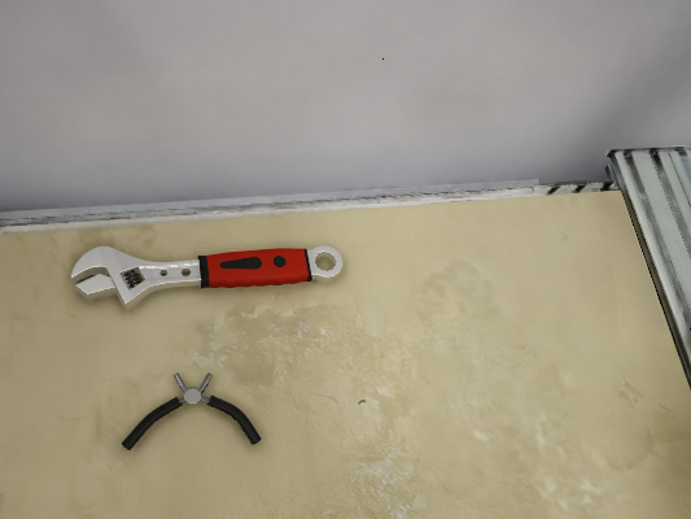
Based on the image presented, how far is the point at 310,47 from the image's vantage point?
0.69 meters

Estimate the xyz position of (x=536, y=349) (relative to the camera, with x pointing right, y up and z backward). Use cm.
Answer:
(17.8, -8.4, -76.5)

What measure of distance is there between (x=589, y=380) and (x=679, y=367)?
0.295 ft

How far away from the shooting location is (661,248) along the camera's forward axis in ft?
2.77

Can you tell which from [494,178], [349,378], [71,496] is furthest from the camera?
[494,178]

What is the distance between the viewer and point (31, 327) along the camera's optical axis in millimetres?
736

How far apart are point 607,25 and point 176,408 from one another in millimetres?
502

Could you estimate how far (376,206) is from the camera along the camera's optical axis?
0.85 m

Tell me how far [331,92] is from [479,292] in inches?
9.39

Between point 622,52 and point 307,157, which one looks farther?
point 307,157

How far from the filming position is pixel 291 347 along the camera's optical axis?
2.450 ft

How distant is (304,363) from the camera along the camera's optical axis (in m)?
0.74

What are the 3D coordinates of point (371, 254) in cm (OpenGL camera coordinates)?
(2.6, 0.5, -80.3)

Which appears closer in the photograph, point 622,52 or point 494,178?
point 622,52

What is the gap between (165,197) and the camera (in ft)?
2.79

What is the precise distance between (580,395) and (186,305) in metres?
0.37

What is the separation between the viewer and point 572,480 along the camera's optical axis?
2.315 feet
